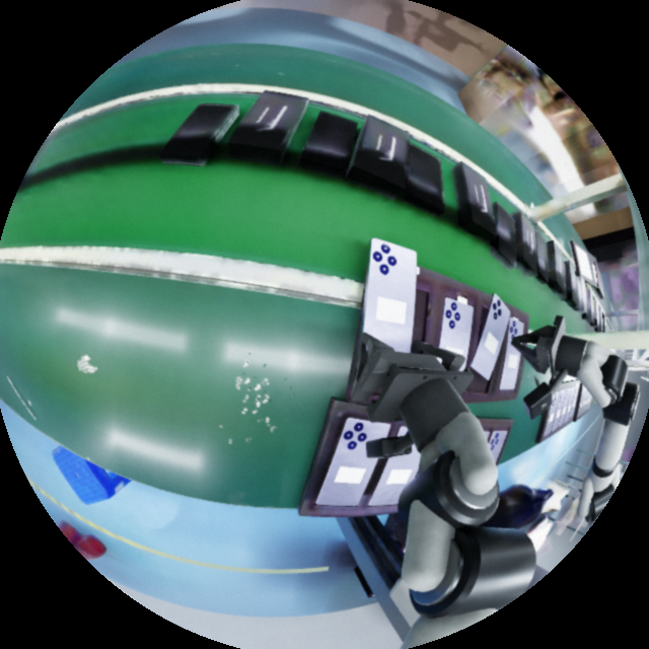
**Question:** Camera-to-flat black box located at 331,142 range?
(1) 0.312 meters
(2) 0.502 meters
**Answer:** 1

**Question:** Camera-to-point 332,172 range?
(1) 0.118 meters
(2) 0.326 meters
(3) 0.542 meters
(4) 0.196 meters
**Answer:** 2

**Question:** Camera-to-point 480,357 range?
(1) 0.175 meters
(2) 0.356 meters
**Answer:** 2

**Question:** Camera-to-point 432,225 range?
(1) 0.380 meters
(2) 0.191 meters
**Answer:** 1

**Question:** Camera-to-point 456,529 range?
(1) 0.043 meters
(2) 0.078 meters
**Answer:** 2

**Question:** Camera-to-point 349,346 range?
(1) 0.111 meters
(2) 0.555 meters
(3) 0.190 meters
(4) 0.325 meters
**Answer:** 4

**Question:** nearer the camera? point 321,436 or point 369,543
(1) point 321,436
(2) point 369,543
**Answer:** 1

